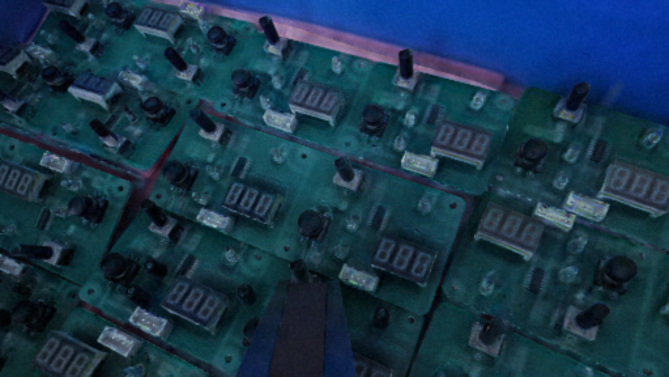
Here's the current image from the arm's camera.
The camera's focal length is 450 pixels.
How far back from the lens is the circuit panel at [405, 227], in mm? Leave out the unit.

187

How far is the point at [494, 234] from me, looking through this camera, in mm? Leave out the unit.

176

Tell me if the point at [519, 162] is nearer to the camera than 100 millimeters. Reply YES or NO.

NO

